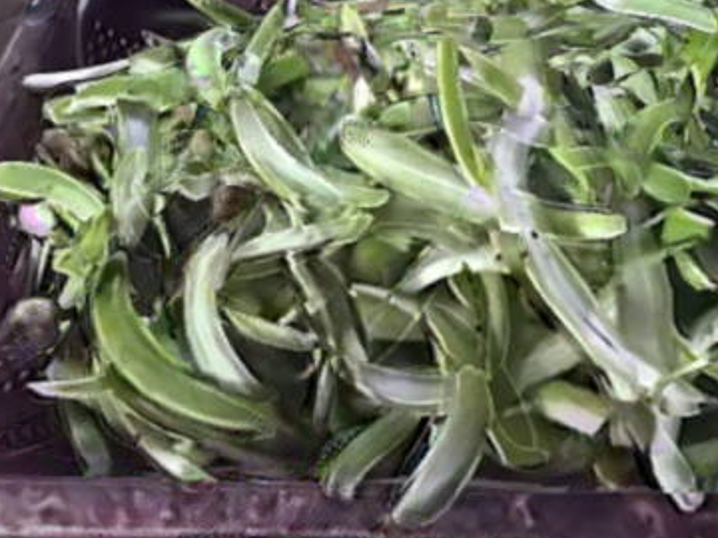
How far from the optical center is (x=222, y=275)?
0.304m

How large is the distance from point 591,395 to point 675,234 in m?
0.085

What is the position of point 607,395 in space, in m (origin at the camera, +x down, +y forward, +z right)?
(0.047, 0.288, 0.093)

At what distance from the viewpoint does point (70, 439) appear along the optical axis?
313mm

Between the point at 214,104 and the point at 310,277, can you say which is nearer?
the point at 310,277

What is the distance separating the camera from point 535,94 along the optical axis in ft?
1.116

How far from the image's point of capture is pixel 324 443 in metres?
0.312

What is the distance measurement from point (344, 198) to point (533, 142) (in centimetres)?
8.1

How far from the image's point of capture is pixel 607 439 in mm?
283

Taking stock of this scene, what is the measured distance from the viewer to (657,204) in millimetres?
325

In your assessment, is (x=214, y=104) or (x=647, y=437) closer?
(x=647, y=437)

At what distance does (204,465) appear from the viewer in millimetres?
298

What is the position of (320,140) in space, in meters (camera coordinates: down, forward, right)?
(-0.071, 0.424, -0.021)

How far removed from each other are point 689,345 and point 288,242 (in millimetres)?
162

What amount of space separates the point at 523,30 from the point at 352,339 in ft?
0.616

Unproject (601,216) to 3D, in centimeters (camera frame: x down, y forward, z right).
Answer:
(-2.0, 29.0, 9.2)

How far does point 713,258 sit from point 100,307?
0.843 feet

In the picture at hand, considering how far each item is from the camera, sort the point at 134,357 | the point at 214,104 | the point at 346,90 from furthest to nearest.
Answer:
the point at 346,90 → the point at 214,104 → the point at 134,357

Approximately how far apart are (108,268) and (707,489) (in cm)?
27.0

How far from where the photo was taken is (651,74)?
0.369 m

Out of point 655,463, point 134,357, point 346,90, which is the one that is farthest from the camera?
point 346,90

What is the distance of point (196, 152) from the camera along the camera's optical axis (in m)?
0.400
